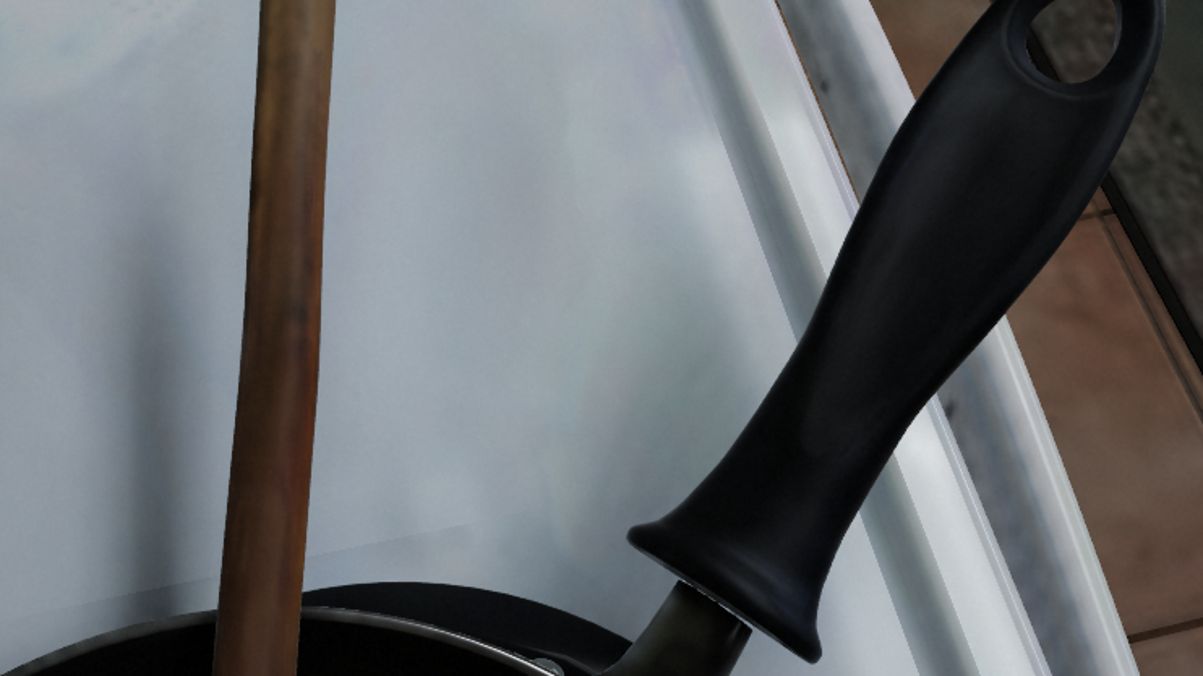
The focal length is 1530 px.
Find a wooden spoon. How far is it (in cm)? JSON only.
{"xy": [273, 556], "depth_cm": 25.6}
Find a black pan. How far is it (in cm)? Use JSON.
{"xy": [908, 297], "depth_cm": 25.9}
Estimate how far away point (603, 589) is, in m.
0.315
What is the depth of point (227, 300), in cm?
34.8
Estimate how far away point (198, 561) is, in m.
0.318
